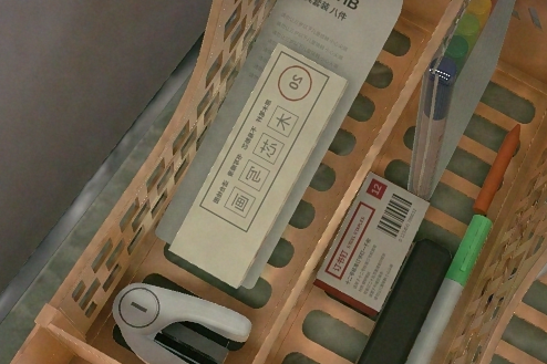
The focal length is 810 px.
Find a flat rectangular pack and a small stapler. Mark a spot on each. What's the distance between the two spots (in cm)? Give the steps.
Flat rectangular pack: pixel (240, 177), depth ≈ 39.9 cm
Small stapler: pixel (199, 331), depth ≈ 38.7 cm
Gap across the image ≈ 7.6 cm
Depth gap = 39.9 - 38.7 = 1.2 cm
Straight-line distance = √(gap across the image² + depth gap²) = √(7.6² + 1.2²) = 7.7 cm
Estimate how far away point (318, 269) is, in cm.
42.1
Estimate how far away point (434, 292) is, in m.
0.408
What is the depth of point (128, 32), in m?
0.422
